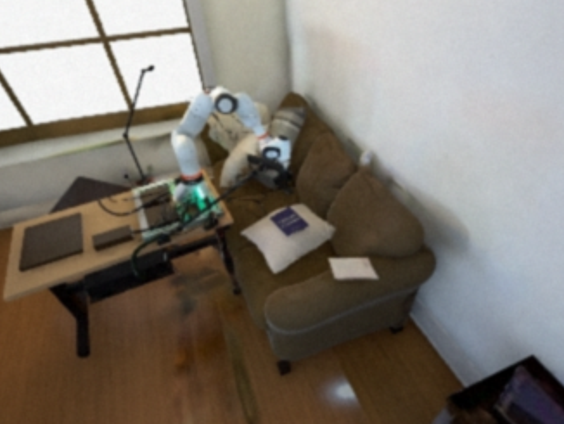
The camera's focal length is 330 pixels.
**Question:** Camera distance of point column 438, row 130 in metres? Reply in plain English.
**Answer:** Judging by eye, point column 438, row 130 is 1.56 meters from the camera.

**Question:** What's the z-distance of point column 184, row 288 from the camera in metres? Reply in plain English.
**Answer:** Judging by eye, point column 184, row 288 is 2.49 meters from the camera.

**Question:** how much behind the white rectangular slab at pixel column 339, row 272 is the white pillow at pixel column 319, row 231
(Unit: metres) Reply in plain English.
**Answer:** In this image, the white pillow at pixel column 319, row 231 is behind the white rectangular slab at pixel column 339, row 272 by roughly 0.44 meters.

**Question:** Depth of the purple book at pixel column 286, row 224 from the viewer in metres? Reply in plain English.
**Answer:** From the lens, the purple book at pixel column 286, row 224 is about 2.01 meters away.

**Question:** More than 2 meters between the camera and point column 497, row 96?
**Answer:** no

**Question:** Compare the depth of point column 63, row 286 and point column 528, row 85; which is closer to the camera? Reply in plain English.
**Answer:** Comparing how far point column 63, row 286 and point column 528, row 85 are from the camera, the nearer is point column 528, row 85.

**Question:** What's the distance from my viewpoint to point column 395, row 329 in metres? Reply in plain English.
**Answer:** Point column 395, row 329 has a depth from the camera of 2.04 meters.

